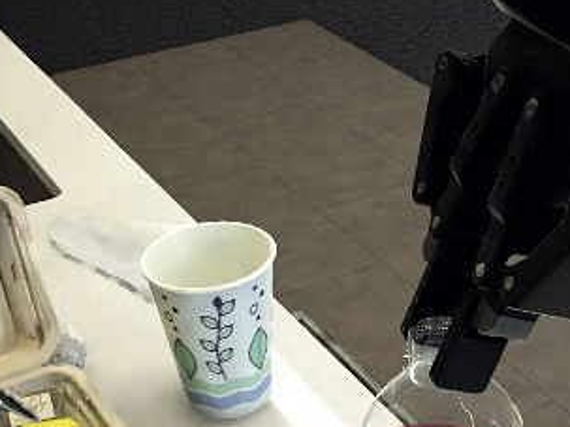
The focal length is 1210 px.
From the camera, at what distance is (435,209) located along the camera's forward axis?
0.43 metres

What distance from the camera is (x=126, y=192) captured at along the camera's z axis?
45.07 inches

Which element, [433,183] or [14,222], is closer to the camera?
[433,183]

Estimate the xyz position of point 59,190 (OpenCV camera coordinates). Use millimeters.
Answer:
(-213, -21, 1167)

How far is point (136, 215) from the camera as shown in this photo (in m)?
1.10

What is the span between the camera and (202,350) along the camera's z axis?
0.79 m

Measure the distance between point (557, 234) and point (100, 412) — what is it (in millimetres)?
479

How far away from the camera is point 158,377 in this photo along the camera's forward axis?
0.88 metres

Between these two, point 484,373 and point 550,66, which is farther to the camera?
point 484,373

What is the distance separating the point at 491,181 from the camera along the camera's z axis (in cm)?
42.2

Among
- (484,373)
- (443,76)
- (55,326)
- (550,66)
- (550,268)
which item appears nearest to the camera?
(550,268)

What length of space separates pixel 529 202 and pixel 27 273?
0.54m

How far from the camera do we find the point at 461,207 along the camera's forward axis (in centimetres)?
42.5

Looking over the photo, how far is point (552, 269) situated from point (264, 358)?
1.530 ft

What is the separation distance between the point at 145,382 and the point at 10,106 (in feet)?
1.88

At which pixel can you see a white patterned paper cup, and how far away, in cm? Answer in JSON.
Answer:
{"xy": [232, 296], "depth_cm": 76.9}

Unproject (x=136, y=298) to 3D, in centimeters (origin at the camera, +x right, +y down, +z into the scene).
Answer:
(-11.8, 6.8, 97.5)

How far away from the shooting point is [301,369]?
871 millimetres
